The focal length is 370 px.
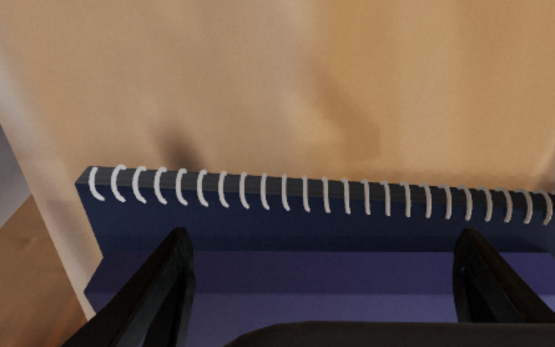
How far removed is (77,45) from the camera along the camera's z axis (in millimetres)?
131

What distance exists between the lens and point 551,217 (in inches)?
5.65

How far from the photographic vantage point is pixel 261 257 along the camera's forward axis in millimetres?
166

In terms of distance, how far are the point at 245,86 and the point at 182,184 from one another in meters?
0.048

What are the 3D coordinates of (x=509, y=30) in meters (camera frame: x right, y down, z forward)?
(0.076, -0.047, 0.110)

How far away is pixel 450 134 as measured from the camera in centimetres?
13.7

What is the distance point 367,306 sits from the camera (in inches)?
6.00

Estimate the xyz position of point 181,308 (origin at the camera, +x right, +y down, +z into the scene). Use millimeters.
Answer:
(-30, 42, 122)

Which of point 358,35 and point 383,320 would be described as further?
point 383,320

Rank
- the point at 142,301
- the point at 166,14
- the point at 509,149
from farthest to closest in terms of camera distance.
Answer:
the point at 509,149, the point at 166,14, the point at 142,301

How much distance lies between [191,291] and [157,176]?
0.047 meters

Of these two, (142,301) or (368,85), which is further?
(368,85)

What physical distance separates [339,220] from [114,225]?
97mm

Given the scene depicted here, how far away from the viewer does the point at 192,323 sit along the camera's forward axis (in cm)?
16.9

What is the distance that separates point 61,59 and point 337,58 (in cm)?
9.7

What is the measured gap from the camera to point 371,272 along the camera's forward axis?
6.10 inches

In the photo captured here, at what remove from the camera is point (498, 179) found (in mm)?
149

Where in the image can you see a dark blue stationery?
(129, 205)
